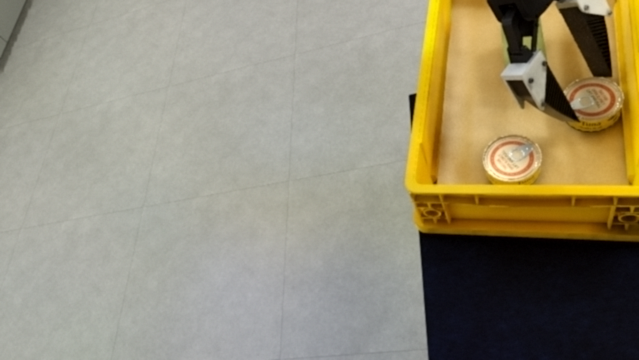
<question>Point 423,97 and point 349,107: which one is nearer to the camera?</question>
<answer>point 423,97</answer>
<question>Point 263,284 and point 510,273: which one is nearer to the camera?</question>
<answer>point 510,273</answer>
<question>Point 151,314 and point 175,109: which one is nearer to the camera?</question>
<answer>point 151,314</answer>
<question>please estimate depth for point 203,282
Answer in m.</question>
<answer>1.74 meters</answer>
